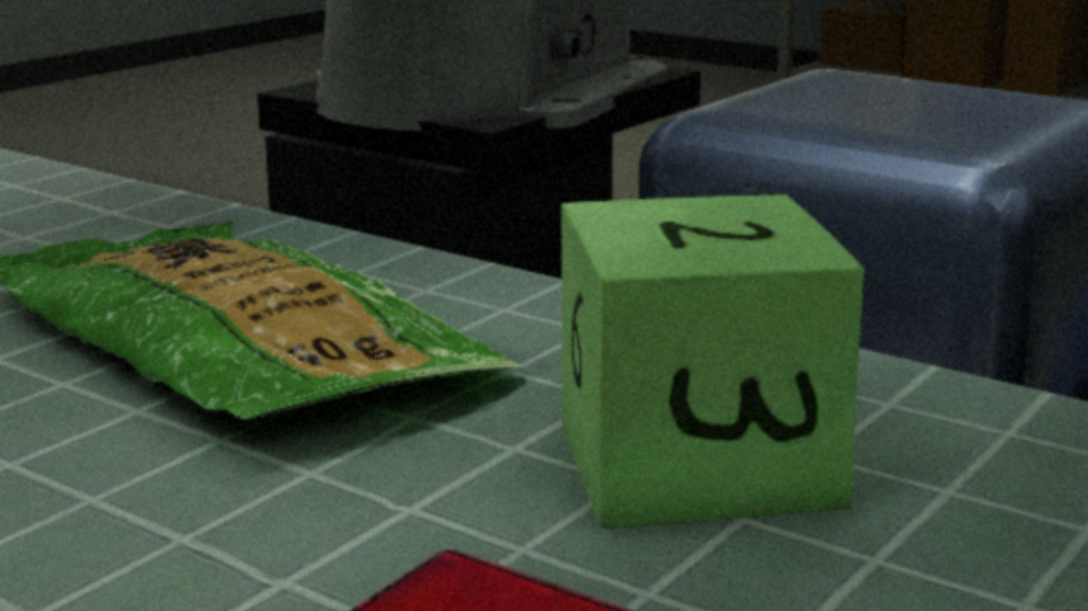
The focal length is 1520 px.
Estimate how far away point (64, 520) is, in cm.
41.2
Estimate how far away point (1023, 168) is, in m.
0.68
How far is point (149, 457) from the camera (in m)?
0.45
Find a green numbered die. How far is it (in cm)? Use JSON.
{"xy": [679, 339], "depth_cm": 39.7}
